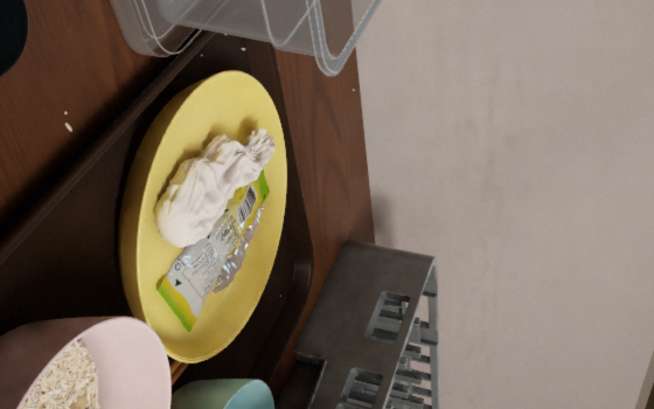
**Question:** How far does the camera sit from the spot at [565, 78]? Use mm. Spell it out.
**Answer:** Six hundred thirty-eight millimetres.

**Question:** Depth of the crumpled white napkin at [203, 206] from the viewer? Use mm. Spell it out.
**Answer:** Three hundred ninety-five millimetres.

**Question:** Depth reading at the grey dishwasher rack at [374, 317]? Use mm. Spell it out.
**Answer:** Six hundred seventy-nine millimetres.

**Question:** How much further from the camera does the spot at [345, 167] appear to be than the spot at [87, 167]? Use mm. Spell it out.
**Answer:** Four hundred ten millimetres.

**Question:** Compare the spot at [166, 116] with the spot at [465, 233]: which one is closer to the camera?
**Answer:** The spot at [166, 116].

